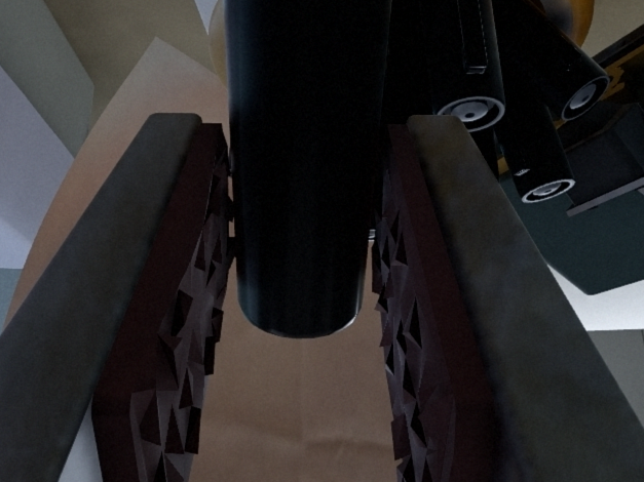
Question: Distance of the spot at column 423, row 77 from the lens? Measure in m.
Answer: 0.184

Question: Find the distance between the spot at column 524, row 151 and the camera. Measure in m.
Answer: 0.173

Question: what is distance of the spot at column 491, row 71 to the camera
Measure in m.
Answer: 0.133

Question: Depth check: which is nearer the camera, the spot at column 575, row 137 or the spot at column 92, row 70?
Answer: spot at column 575, row 137

